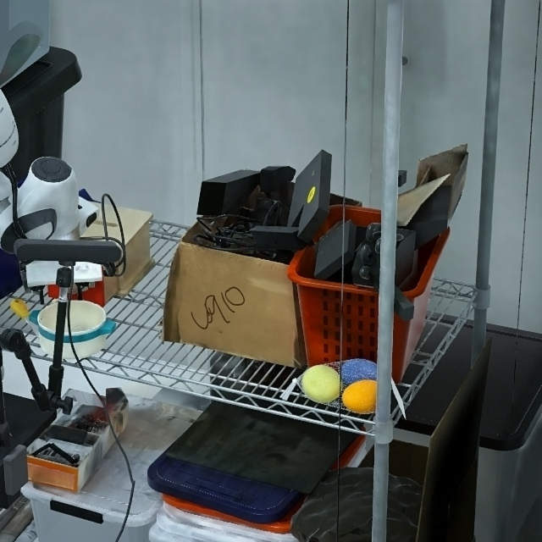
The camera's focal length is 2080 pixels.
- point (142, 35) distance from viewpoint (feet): 15.3
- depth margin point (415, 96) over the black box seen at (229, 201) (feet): 2.3
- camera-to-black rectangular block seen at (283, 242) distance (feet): 12.0
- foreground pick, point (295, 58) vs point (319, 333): point (319, 333)
